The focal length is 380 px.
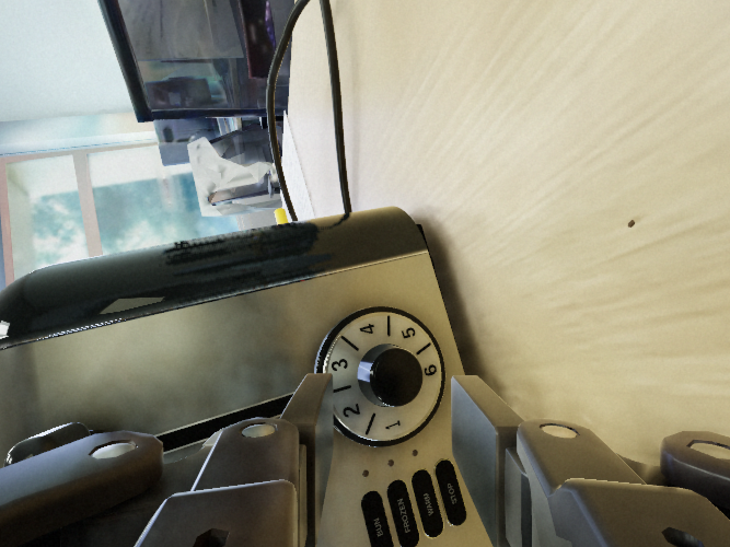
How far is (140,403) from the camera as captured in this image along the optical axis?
12.6cm

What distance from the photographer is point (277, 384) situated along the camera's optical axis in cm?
13.7

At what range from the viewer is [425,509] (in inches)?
5.57

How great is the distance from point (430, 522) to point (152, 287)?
13.2 cm

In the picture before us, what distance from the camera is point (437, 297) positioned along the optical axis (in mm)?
161

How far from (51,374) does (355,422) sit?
0.10 metres

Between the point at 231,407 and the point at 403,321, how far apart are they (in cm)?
6.9

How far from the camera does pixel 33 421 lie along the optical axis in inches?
4.70

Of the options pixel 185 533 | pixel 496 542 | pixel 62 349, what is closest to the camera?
pixel 185 533

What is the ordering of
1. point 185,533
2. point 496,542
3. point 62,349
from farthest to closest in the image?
point 62,349 > point 496,542 > point 185,533

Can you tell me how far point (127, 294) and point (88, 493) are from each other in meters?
0.10

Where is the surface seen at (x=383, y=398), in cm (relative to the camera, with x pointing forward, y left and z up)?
(12.6, -0.6, -4.2)

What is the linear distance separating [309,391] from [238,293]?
6.7cm

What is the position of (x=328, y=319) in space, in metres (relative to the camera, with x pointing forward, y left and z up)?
(0.146, 0.014, -0.018)

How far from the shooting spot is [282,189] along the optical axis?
350mm

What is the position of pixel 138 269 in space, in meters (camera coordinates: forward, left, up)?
(0.139, 0.082, 0.001)

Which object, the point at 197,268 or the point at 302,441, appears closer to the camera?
the point at 302,441

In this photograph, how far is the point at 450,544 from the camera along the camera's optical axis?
14.3 centimetres

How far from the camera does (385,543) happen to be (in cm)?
13.6

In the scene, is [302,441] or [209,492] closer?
[209,492]

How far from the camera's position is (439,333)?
0.16m

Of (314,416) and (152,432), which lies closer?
(314,416)

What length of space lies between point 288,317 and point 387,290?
0.136 feet
